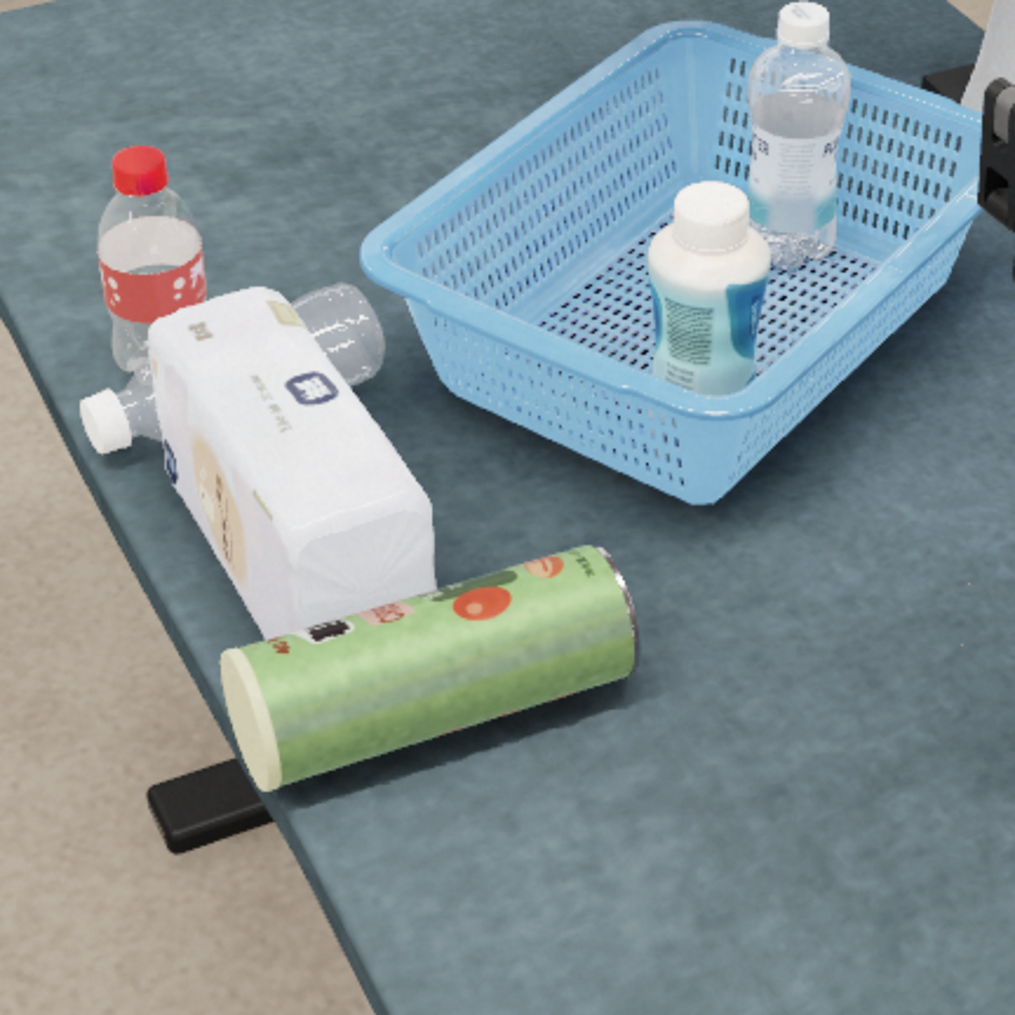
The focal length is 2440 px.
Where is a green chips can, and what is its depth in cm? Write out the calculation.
Location: (468, 630)
Edge pixels: (269, 714), (631, 605)
Span in pixels = √((631 - 269)² + (714 - 605)²) = 378 px
Actual span ≈ 18.7 cm
Depth = focal length · actual span / span in pixels = 2440 · 18.7 / 378 = 120.7 cm
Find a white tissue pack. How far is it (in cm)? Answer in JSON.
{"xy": [313, 489], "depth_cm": 119.1}
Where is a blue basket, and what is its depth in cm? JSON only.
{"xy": [684, 52], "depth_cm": 155.2}
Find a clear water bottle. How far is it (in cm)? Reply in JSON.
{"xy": [781, 160], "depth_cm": 146.1}
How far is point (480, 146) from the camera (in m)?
1.635
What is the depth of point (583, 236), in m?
1.512
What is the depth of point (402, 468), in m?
1.209
